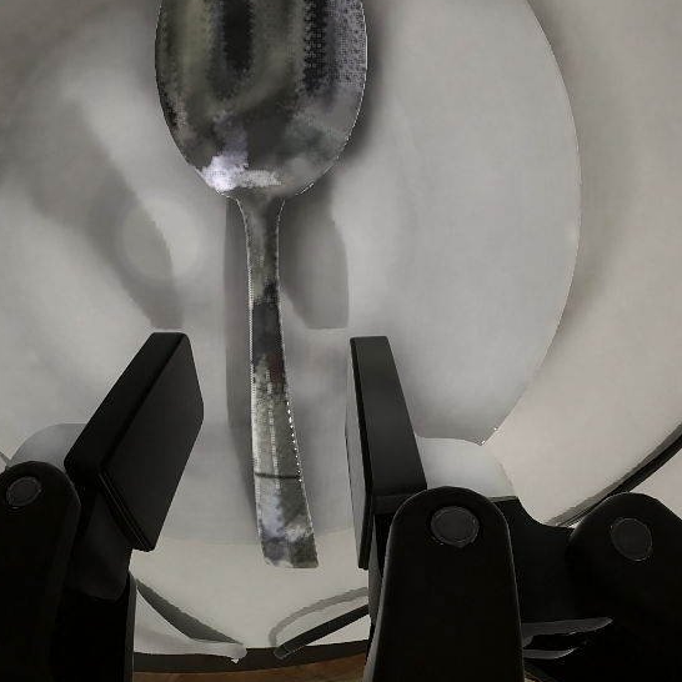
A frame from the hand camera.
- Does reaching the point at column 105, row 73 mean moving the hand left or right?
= left
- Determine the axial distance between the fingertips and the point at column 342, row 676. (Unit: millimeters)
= 26
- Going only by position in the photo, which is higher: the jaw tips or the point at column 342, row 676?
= the jaw tips
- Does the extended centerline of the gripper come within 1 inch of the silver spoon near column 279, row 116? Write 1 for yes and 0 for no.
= 0
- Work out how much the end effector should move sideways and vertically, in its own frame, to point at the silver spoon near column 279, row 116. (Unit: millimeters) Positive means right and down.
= (2, -48)
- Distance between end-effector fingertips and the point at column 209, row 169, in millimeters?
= 41
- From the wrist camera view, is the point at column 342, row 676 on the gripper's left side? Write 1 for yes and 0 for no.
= 0
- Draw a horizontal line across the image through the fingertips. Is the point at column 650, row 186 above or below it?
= above
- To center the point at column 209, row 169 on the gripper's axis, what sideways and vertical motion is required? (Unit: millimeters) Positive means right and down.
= (-10, -39)
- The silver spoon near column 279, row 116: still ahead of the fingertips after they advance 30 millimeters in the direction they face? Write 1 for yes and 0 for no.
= 0
